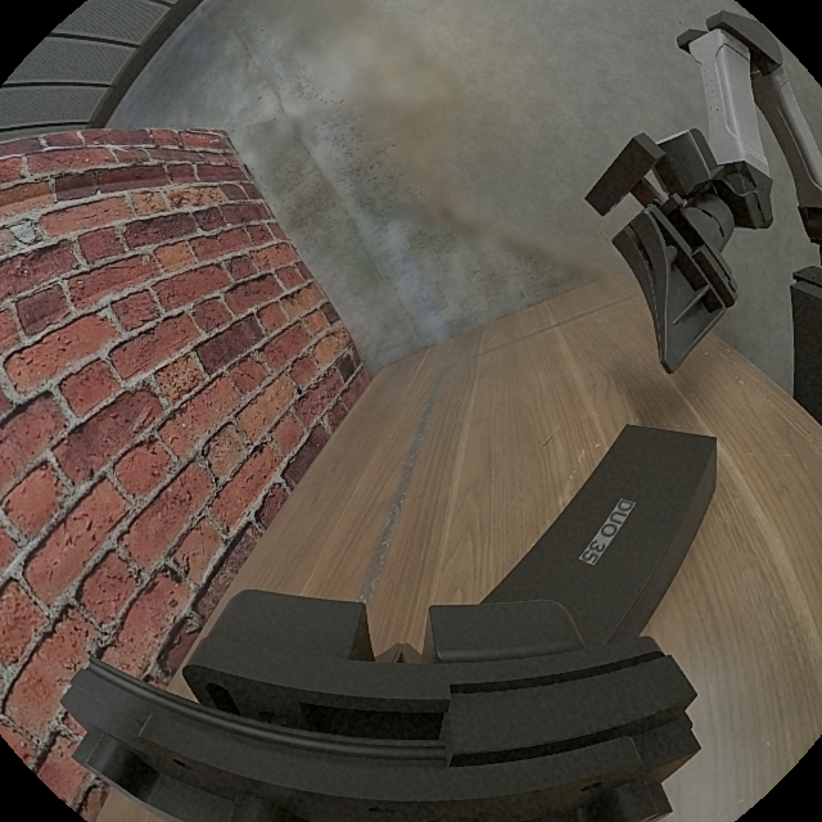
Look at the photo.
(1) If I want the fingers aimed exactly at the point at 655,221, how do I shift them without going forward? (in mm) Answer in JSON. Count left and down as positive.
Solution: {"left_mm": -187, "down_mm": -224}
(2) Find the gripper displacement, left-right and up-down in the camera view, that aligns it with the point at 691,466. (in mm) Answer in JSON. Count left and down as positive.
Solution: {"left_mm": -193, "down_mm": -50}
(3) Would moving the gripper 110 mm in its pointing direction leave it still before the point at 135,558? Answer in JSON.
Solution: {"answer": true}
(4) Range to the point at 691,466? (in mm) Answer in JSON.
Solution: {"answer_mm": 190}
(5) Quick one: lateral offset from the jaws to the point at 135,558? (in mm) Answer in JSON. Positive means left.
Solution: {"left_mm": 352}
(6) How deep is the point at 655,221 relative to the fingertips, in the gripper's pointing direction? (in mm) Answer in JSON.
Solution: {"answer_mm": 124}
